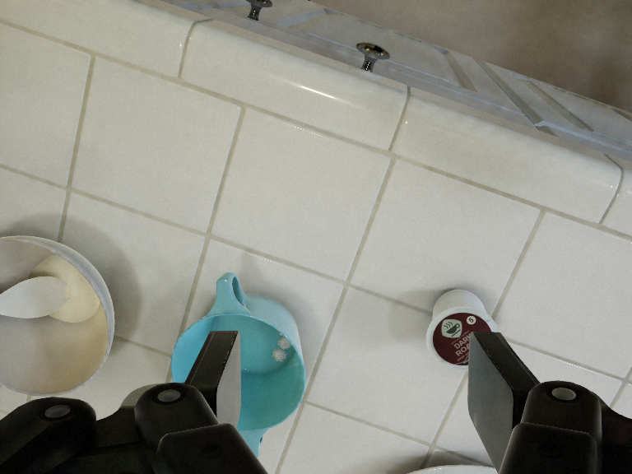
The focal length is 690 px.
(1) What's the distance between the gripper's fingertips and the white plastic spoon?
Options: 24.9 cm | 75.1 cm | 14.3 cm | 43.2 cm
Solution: 43.2 cm
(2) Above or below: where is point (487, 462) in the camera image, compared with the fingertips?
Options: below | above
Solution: below
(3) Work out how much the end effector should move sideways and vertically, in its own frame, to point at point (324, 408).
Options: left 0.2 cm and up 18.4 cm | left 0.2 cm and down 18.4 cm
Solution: left 0.2 cm and down 18.4 cm
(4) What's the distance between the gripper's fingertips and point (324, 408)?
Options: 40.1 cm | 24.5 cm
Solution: 40.1 cm
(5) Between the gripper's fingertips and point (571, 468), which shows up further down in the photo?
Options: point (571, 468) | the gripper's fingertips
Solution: point (571, 468)
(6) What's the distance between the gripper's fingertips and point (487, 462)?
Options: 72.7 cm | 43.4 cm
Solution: 43.4 cm
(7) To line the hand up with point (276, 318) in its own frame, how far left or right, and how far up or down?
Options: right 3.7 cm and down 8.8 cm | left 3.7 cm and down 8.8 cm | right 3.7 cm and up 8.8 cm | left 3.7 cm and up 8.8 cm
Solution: left 3.7 cm and down 8.8 cm
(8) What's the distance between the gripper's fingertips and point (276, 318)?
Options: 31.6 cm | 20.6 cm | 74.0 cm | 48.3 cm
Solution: 31.6 cm
